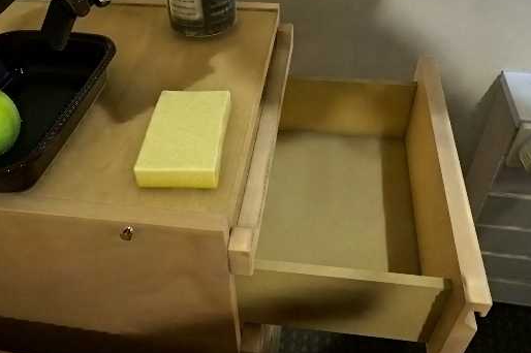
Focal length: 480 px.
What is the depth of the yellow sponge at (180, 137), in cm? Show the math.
Physical span ≈ 6.8 cm
Edges: (146, 132), (223, 145)
Span in the image = sqrt((223 - 146)^2 + (145 - 132)^2) = 78 px
Distance from the camera = focal length * physical span / span in the image = 480 * 6.8 / 78 = 41.8 cm
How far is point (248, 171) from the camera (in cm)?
47.0
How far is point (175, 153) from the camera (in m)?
0.398
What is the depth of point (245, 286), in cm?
46.8
